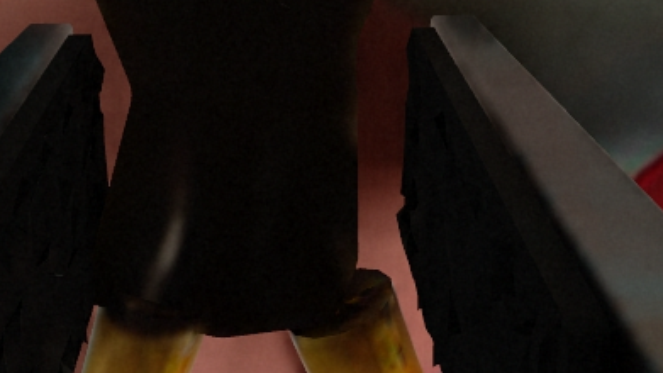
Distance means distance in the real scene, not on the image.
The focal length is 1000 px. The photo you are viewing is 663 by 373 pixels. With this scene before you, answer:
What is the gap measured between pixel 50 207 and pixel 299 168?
0.070 feet

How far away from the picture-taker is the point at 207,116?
0.264ft

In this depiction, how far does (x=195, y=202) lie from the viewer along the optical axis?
8.3cm

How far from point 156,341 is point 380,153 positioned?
1.55 inches

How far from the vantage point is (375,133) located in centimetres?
11.4

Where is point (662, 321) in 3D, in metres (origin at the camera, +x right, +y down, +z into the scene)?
(0.014, 0.006, 0.044)

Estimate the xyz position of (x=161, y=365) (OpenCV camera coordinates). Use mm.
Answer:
(-15, 16, 88)

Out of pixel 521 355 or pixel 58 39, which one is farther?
pixel 58 39

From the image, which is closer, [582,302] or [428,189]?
[582,302]

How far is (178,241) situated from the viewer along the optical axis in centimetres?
8.5

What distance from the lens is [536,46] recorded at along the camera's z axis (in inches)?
4.37

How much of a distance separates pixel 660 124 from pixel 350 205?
0.05 meters

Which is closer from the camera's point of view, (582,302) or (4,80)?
(582,302)

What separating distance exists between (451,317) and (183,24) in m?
0.03

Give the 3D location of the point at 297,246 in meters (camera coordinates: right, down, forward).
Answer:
(-0.003, 0.005, 0.085)

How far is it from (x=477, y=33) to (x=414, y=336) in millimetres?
52

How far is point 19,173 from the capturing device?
6.3 cm

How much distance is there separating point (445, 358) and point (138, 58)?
0.110 ft

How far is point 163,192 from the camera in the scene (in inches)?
3.27

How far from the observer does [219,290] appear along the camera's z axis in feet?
0.28

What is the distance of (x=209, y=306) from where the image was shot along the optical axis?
0.285 feet
